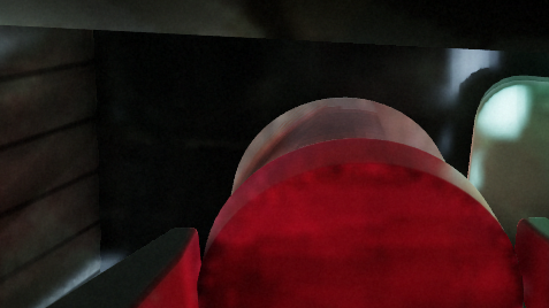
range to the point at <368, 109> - 0.128 m
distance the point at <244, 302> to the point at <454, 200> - 0.037 m
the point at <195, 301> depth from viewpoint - 0.102 m
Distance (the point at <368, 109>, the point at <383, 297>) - 0.041 m
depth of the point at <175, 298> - 0.089 m
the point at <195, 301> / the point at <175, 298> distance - 0.013 m
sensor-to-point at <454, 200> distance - 0.096 m
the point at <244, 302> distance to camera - 0.104 m
